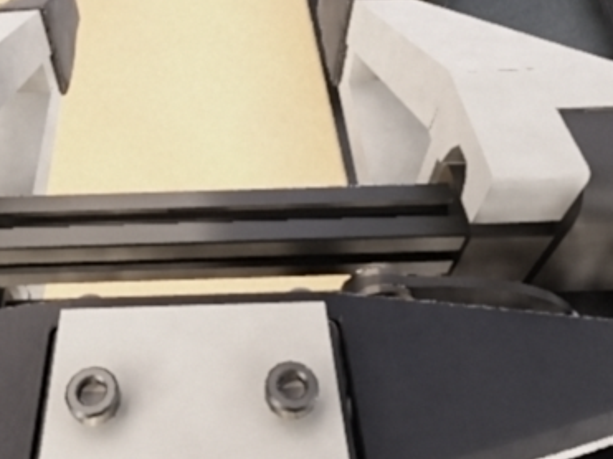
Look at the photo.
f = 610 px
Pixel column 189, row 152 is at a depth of 0.26 metres.
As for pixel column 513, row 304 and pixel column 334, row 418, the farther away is pixel column 513, row 304.
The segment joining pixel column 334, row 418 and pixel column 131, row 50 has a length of 0.23 metres.
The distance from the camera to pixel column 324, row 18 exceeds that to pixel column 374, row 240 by 0.06 metres.
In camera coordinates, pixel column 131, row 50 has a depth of 0.25 metres.
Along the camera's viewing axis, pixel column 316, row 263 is 0.09 metres out.
